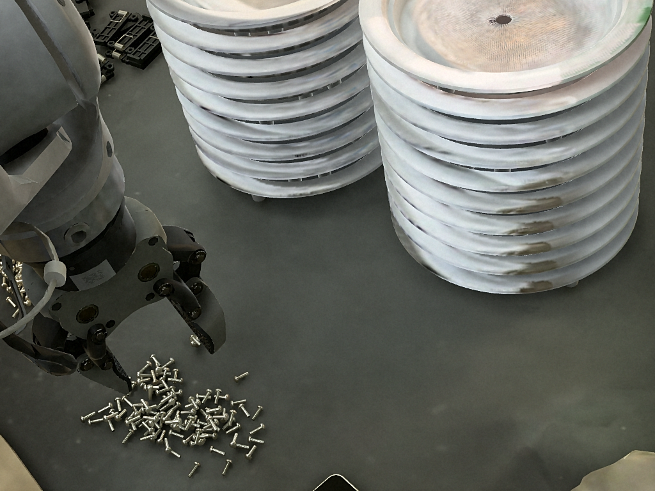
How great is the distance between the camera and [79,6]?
109.7 centimetres

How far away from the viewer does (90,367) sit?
647 millimetres

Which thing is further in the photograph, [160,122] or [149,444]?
[160,122]

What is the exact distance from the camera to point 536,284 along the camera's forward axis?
773 millimetres

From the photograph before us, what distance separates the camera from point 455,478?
2.366 feet

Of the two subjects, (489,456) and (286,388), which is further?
(286,388)

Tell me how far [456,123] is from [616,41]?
103 millimetres

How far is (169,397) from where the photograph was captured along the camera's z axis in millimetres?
782

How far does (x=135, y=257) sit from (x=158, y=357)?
22.8cm

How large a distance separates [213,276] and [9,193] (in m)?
0.419

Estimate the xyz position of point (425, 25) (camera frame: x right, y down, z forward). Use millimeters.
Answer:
(61, -137, 718)

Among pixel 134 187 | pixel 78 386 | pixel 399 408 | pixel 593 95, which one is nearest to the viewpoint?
pixel 593 95

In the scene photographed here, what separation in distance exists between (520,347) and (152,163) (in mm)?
355

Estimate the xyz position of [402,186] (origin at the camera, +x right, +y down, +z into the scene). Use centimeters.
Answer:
(5.0, -4.0, 76.7)

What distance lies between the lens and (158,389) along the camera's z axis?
31.21 inches

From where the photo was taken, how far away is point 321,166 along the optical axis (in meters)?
0.849

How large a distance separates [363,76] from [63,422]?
1.051ft

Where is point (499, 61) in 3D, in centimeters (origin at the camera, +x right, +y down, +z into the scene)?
(10.3, -11.0, 68.5)

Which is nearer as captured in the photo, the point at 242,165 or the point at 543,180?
the point at 543,180

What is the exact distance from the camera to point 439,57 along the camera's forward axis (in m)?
0.695

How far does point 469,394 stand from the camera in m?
0.760

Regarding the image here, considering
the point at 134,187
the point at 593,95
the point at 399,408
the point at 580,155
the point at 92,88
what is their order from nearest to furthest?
the point at 92,88, the point at 593,95, the point at 580,155, the point at 399,408, the point at 134,187

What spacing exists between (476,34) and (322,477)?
0.295 metres
